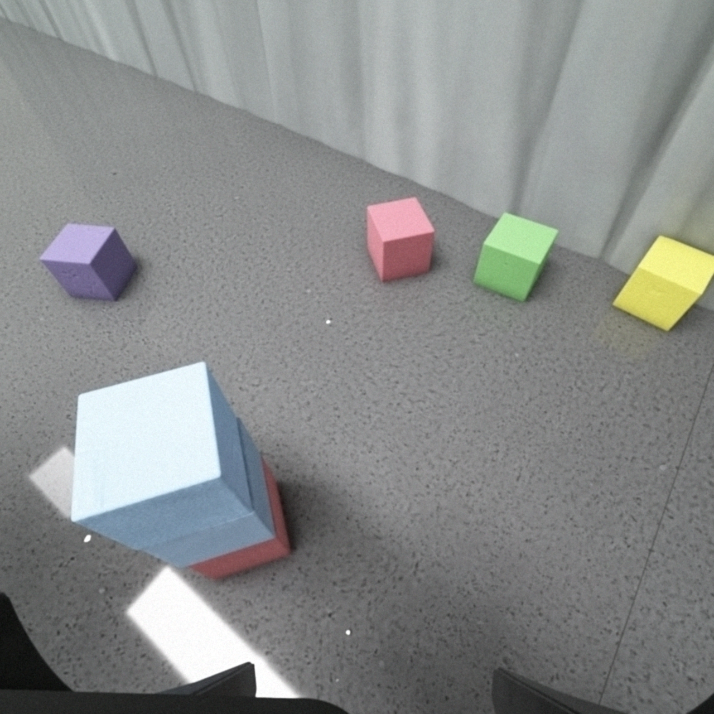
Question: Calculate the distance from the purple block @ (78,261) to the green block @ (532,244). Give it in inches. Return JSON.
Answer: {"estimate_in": 16.7}

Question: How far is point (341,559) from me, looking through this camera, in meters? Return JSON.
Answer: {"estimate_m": 0.301}

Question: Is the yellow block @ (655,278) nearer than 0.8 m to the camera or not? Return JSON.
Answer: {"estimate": true}

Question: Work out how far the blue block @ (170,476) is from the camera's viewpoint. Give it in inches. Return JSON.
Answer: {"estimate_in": 6.6}

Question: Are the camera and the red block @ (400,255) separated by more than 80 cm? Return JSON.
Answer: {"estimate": false}

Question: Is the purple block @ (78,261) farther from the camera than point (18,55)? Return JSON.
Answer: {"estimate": false}

